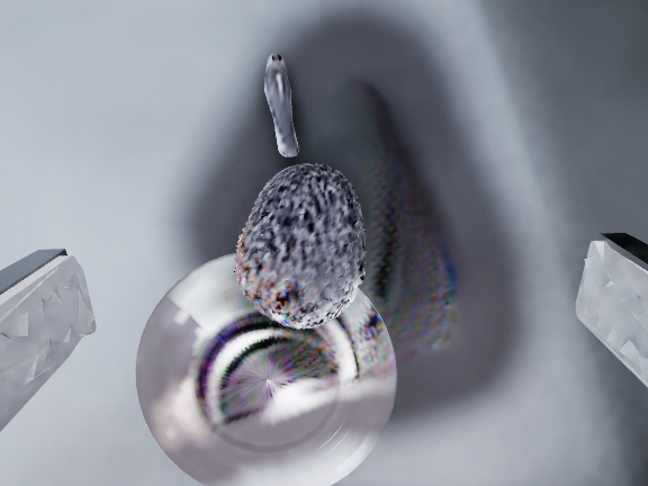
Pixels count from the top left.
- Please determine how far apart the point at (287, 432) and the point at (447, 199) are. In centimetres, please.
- Around 15.4 centimetres
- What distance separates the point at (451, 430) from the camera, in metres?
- Around 0.229 metres
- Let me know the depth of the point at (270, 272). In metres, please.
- Around 0.186 metres
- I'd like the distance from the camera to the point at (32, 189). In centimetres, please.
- Around 22.8 centimetres
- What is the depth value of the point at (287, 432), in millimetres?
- Around 234 millimetres
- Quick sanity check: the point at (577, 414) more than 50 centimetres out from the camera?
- No
